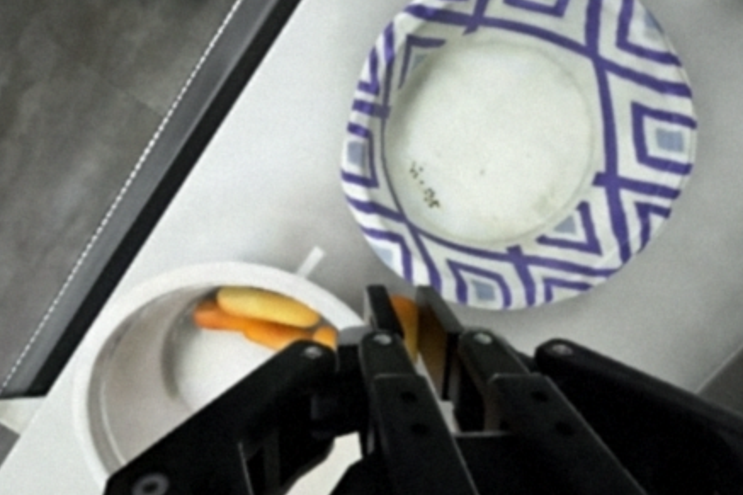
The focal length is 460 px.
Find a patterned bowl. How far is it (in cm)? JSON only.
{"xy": [480, 150], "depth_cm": 23.4}
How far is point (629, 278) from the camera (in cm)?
24.4
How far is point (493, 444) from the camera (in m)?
0.09
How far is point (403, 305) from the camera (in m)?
0.16
